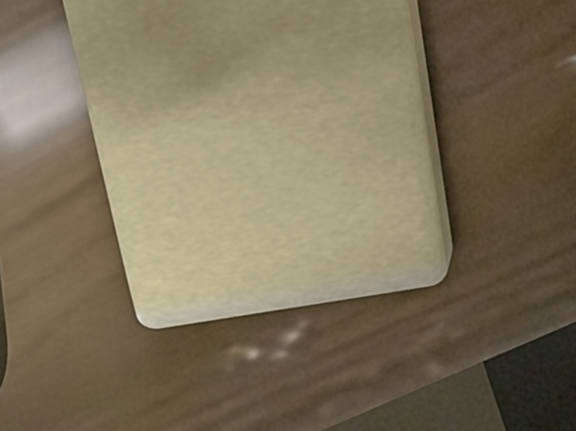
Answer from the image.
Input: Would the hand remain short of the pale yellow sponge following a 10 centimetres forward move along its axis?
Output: no
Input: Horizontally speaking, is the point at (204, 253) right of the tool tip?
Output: no
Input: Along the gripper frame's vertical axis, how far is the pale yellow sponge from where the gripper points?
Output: up 1.8 centimetres
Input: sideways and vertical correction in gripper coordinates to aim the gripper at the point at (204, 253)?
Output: left 2.3 centimetres / down 2.9 centimetres
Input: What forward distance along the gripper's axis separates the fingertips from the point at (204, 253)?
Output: 7.6 centimetres
